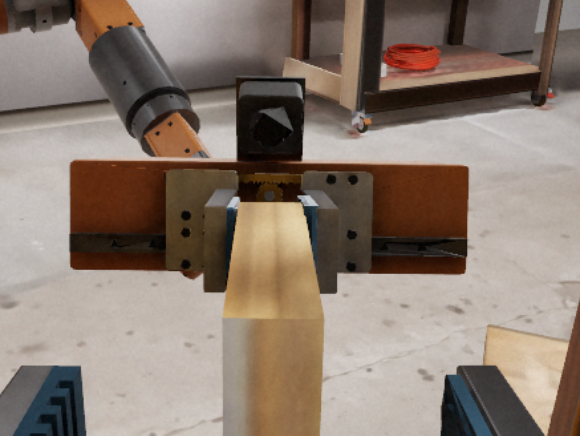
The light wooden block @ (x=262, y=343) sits 0.12 meters from the camera.
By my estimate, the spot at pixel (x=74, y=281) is 1.55 meters from the camera.
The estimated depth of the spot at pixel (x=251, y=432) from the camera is 0.13 meters.
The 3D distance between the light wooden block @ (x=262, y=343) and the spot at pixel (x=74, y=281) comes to 1.51 meters.
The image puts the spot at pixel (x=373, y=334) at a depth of 1.41 meters.
